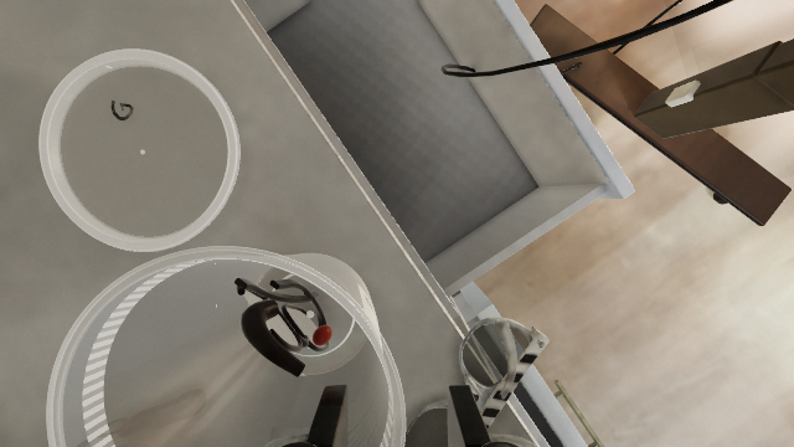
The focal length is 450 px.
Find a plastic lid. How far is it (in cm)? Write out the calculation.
Position in the image: (101, 168)
Opposite edges: (65, 75), (211, 222)
Apparent span = √((211 − 65)² + (222 − 75)²) = 207 px
True span ≈ 11.8 cm
Depth = focal length × true span / apparent span = 450 × 11.8 / 207 = 25.7 cm
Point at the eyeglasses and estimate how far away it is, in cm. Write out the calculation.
Position in the image: (514, 349)
Opposite edges: (461, 343), (518, 383)
Apparent span = √((518 − 461)² + (383 − 343)²) = 70 px
True span ≈ 3.9 cm
Depth = focal length × true span / apparent span = 450 × 3.9 / 70 = 25.1 cm
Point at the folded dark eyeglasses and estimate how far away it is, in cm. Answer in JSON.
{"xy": [288, 327], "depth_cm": 21.0}
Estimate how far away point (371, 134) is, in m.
0.753
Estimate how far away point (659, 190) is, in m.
0.890
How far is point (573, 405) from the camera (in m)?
0.660
